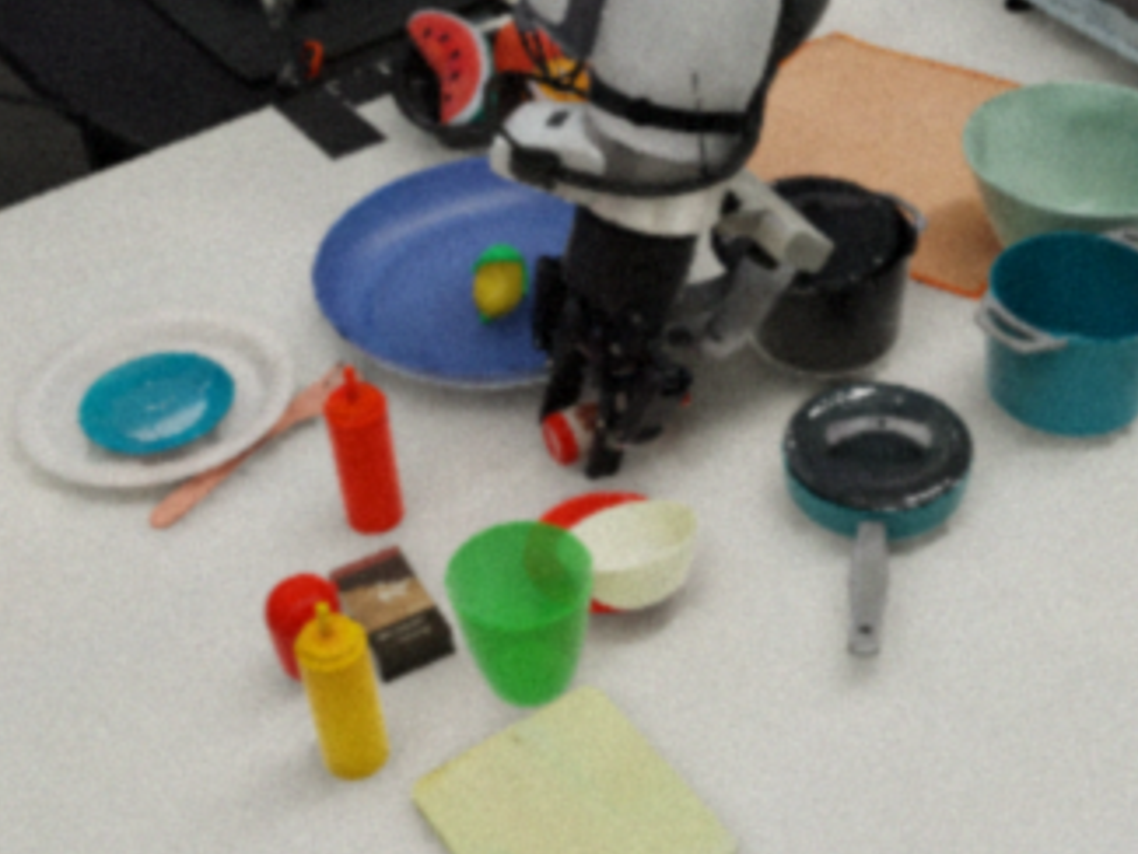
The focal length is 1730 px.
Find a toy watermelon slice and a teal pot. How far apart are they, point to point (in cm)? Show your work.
Toy watermelon slice: at (463, 50), depth ≈ 135.3 cm
Teal pot: at (1094, 372), depth ≈ 103.4 cm
Gap across the image ≈ 48.7 cm
Depth gap = 135.3 - 103.4 = 31.9 cm
Total distance = √(gap across the image² + depth gap²) = √(48.7² + 31.9²) = 58.2 cm
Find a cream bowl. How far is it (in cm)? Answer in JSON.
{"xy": [635, 544], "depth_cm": 99.5}
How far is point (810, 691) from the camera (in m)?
0.930
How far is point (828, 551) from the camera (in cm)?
100.9
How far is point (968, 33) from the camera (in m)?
1.469
